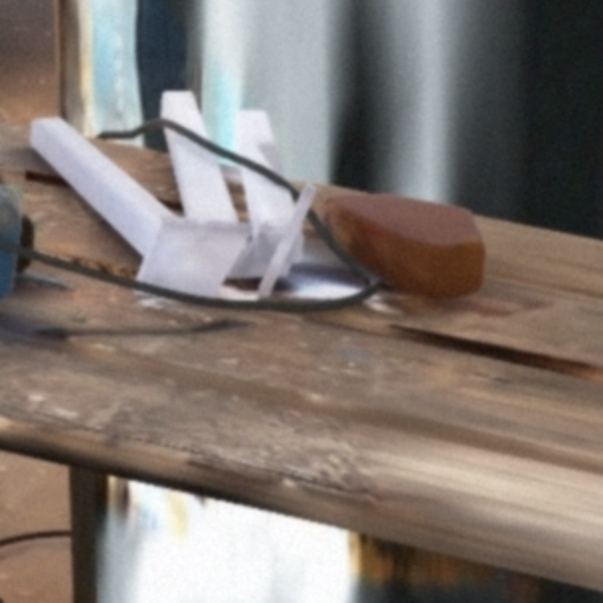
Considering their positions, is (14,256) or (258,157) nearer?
(14,256)

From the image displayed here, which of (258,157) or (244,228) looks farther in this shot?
(258,157)

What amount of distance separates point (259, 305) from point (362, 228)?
15.0cm

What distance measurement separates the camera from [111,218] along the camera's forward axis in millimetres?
4252

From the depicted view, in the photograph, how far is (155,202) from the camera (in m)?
4.234

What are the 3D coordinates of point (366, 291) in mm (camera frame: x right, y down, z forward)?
(55, -8, 4142)

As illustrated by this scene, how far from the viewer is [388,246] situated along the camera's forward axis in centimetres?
416.4

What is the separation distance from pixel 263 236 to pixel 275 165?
222 millimetres

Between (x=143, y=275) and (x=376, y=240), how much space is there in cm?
20.9

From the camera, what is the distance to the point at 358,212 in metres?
4.222

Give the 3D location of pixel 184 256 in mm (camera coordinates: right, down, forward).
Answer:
(-97, -38, 4109)

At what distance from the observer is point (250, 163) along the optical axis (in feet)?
14.227

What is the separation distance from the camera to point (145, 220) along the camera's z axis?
4.179 m

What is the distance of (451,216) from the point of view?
4226 mm

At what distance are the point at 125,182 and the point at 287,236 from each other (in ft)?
0.668

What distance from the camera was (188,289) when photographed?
13.552 feet

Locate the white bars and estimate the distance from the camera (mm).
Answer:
(279, 200), 4258 mm

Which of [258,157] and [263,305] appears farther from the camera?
[258,157]
